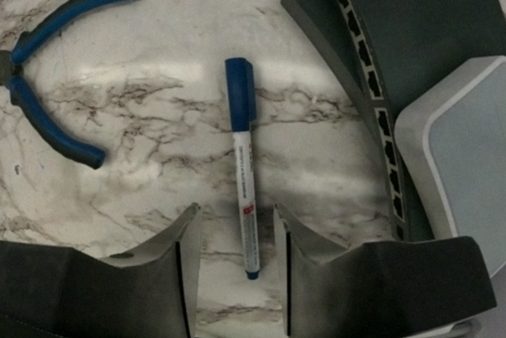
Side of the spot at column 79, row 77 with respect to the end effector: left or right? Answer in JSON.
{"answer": "left"}

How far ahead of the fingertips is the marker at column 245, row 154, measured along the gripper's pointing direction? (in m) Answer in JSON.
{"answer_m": 0.026}

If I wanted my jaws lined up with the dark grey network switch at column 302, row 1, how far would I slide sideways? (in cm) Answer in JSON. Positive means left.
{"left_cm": -3.4}

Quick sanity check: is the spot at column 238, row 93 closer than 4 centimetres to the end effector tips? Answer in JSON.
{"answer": false}

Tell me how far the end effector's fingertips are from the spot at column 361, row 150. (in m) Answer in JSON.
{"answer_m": 0.085}

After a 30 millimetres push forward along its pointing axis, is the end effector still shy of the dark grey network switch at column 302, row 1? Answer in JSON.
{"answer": true}

